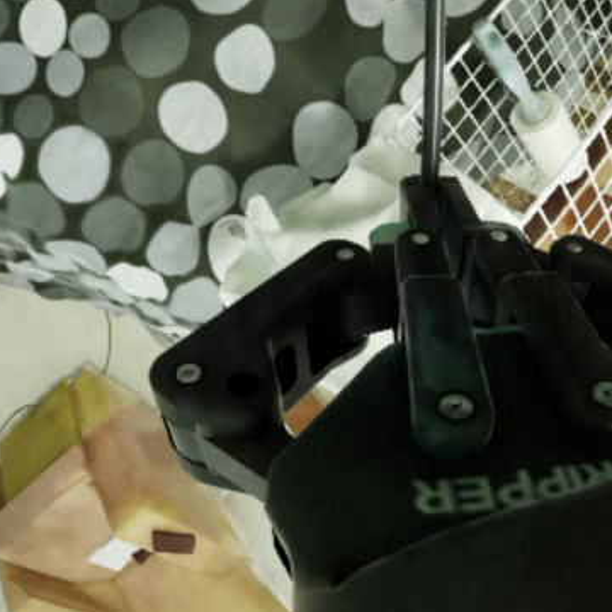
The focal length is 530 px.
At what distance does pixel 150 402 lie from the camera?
178.5 centimetres

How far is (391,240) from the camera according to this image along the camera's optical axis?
133mm

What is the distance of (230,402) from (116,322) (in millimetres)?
1564

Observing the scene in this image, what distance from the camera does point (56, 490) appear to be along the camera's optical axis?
4.084ft

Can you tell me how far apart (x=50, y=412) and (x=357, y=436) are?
1603 mm

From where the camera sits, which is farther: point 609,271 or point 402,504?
point 609,271

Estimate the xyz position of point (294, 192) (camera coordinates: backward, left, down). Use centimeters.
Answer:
(-64.6, 1.4, -13.9)

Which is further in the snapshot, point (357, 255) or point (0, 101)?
point (0, 101)

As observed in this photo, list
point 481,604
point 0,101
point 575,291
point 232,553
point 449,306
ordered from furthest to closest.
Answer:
point 232,553
point 0,101
point 575,291
point 449,306
point 481,604

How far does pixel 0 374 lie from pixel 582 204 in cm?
156.8

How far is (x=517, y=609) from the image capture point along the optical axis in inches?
1.43

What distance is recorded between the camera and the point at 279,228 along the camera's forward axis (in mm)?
437

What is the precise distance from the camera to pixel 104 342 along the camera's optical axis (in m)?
1.56

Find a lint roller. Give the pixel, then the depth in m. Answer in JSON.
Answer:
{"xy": [546, 135], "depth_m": 0.499}

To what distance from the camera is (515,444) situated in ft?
0.25

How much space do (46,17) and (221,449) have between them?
49.1cm

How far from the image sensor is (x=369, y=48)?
591mm

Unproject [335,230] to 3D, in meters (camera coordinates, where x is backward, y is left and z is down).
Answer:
(-0.413, -0.023, -0.059)
